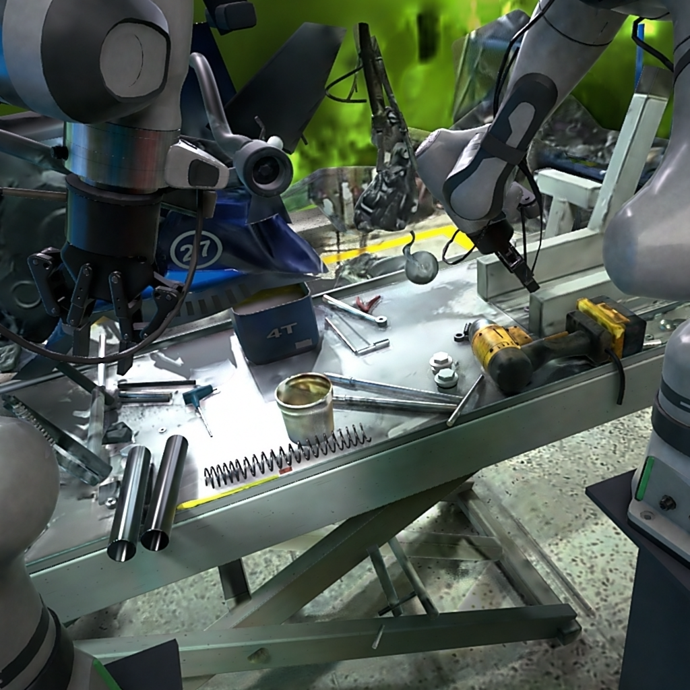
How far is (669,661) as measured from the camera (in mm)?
833

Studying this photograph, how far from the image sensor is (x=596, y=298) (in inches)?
44.00

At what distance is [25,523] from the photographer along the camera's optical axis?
422 millimetres

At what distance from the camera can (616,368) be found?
41.31 inches

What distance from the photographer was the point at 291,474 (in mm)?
917

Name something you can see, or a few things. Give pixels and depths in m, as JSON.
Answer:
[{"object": "silver metal rod", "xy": [435, 395], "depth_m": 1.047}, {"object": "dark coil spring", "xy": [298, 445], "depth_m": 0.943}, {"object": "dark metal pipe", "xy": [133, 494], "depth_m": 0.881}, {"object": "dark metal tube", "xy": [168, 492], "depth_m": 0.872}, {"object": "yellow power drill", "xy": [604, 325], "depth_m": 1.059}]

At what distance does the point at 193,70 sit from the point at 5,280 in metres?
0.47

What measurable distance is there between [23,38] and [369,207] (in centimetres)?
65.3

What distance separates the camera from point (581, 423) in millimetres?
1081

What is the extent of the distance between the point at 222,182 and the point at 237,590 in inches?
32.66

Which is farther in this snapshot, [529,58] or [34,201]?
[529,58]

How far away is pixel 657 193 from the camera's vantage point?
0.59 m

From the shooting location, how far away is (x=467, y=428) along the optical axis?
3.260 ft

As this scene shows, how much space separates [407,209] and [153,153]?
1.824ft

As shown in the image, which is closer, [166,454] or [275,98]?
[275,98]

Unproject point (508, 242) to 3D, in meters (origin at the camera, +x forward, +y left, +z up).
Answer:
(1.144, -0.300, 0.187)

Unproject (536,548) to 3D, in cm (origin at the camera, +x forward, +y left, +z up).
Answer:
(164.7, -50.5, -53.7)

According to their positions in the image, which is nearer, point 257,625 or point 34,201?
point 34,201
